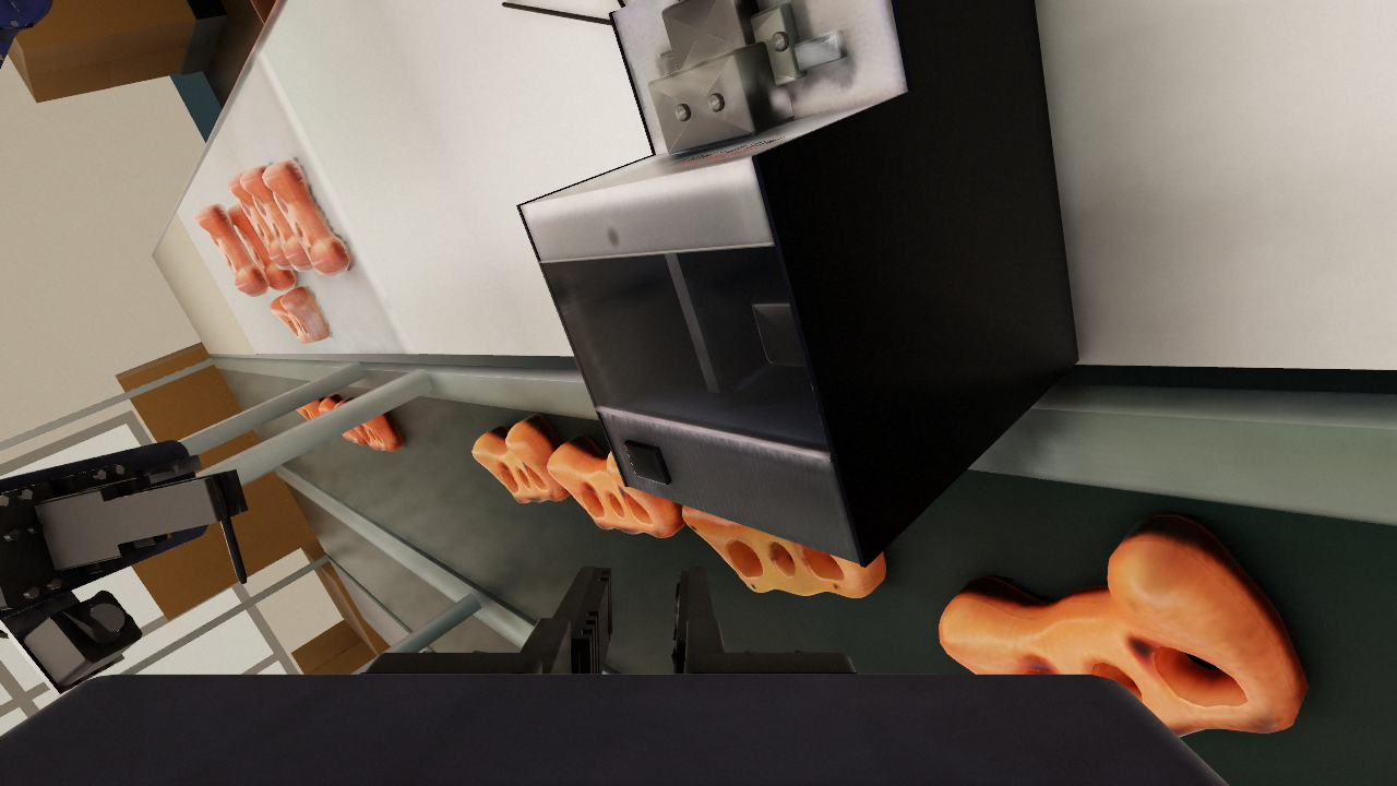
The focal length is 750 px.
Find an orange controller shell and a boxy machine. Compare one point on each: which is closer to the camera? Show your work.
Orange controller shell: pixel (334, 258), depth ≈ 91.7 cm
Boxy machine: pixel (879, 308), depth ≈ 21.2 cm
Depths: 21.2 < 91.7
Answer: boxy machine
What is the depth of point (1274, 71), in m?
0.214
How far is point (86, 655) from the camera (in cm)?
26.9
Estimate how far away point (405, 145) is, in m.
0.666
